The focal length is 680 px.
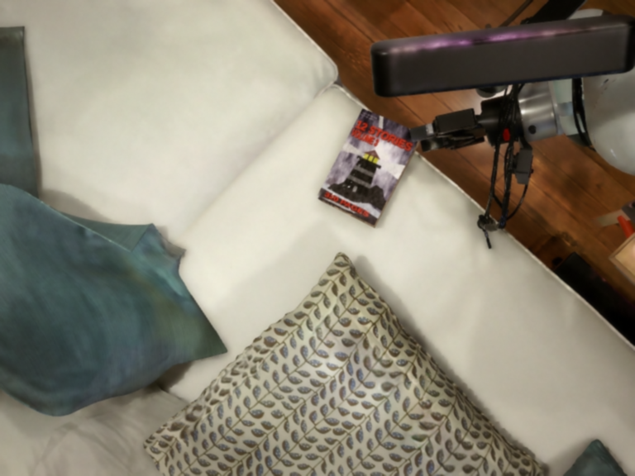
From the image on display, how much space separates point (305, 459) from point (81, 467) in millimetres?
329

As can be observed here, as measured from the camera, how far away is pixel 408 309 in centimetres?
114.7

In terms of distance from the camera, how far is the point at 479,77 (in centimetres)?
45.3

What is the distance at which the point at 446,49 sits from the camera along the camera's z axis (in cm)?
44.4

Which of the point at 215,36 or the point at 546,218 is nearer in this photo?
the point at 215,36

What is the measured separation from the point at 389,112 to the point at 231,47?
559 mm

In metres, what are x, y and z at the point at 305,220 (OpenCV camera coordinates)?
(-0.021, -0.031, 1.179)

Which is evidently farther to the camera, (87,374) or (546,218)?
(546,218)

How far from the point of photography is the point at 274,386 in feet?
3.410

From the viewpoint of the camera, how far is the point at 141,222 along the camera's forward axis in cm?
124.2

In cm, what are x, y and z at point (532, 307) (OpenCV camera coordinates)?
(35.3, 11.5, 111.6)

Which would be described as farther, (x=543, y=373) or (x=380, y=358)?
(x=543, y=373)

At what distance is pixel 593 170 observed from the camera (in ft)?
5.207

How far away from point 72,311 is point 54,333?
4.4 cm

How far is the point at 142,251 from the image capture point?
121.1 centimetres

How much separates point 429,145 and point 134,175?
535mm

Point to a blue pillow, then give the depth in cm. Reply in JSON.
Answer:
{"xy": [79, 314], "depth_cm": 101.5}

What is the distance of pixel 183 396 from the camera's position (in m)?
1.212
